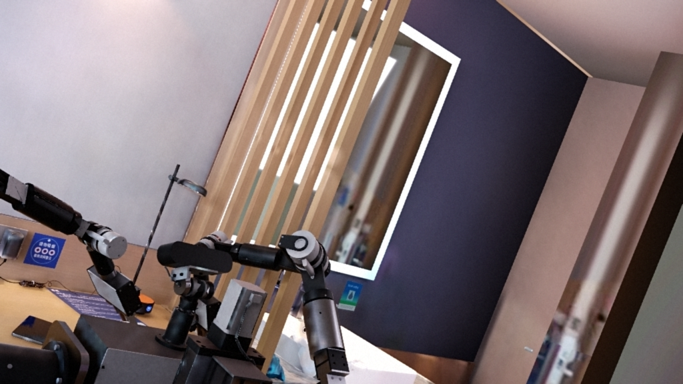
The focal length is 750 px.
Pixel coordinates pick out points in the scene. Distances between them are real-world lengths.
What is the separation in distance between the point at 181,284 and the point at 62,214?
0.336 metres

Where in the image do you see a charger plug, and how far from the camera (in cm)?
(11,251), 206.9 cm

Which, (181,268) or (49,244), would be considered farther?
(49,244)

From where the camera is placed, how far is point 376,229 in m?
3.097

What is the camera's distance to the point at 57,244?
220.6cm

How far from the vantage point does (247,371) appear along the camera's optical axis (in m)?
1.268

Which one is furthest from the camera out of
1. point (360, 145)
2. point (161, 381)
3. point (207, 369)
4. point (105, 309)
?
point (360, 145)

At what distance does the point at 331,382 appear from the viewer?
1.718 m

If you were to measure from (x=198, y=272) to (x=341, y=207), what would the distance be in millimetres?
1482

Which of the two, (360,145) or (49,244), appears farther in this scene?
(360,145)

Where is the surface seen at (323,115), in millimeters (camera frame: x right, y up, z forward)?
(-67, 282, 2743)

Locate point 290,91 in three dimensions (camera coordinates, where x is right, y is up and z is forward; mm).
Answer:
(-178, 350, 2617)

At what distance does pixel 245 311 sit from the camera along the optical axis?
1.288 m

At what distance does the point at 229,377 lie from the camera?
1223 millimetres

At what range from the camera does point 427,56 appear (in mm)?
3011

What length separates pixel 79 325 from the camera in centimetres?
141.7

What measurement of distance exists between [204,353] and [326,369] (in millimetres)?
518

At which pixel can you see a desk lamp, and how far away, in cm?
[184, 183], 226.5 cm

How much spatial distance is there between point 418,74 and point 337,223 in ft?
2.233
